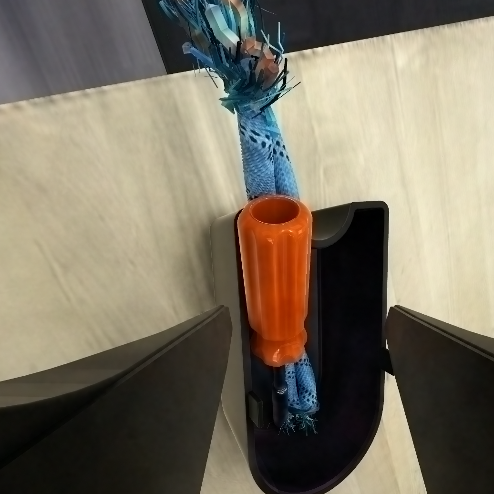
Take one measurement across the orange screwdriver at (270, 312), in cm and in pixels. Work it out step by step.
Actual span ≈ 3.0 cm
Endpoints: (247, 312), (307, 312)
Span in the image = 307 - 247 = 60 px
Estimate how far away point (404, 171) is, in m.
0.29
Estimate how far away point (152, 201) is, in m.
0.20
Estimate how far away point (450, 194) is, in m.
0.33
